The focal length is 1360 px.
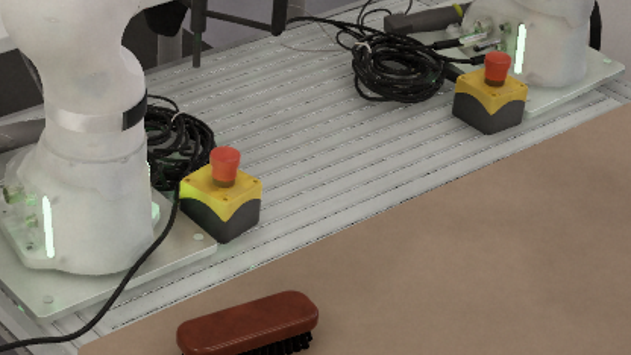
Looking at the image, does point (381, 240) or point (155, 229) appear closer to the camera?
point (381, 240)

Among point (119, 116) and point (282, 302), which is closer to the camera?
point (282, 302)

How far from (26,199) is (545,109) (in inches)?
32.36

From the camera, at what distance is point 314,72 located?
2.068 metres

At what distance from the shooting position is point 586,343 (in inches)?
53.09

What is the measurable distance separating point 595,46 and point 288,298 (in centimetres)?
107.4

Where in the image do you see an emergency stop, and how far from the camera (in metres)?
(213, 185), 1.662 metres

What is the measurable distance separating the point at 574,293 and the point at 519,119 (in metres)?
0.593

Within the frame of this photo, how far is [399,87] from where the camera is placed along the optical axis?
2.049m

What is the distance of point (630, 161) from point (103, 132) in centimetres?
63.2

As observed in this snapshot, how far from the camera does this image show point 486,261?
1450 millimetres

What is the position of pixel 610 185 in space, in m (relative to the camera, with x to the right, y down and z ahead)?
(0.340, 0.009, 1.598)

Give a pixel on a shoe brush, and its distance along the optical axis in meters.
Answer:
[204,336], 1.243 meters

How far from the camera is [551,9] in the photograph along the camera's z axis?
1981 mm

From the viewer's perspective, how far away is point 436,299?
4.549 ft

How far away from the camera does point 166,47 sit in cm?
279.0

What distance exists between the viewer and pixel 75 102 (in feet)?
4.688

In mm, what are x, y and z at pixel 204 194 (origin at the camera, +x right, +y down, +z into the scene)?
(-135, 21, 1647)

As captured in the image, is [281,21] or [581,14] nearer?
[281,21]
